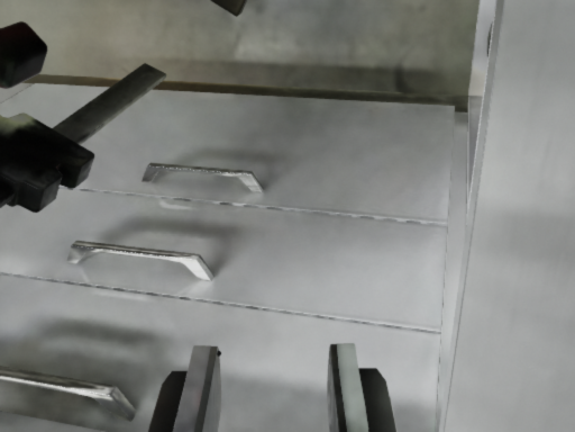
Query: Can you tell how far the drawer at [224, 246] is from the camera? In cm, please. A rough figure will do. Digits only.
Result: 73
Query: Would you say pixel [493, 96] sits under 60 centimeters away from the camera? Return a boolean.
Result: True
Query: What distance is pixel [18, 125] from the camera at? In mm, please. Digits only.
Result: 341
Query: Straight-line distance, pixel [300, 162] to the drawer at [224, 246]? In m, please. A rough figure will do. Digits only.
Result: 0.23
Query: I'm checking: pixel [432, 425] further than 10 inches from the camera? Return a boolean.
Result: True
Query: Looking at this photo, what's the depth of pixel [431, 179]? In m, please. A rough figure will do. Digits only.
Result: 0.85
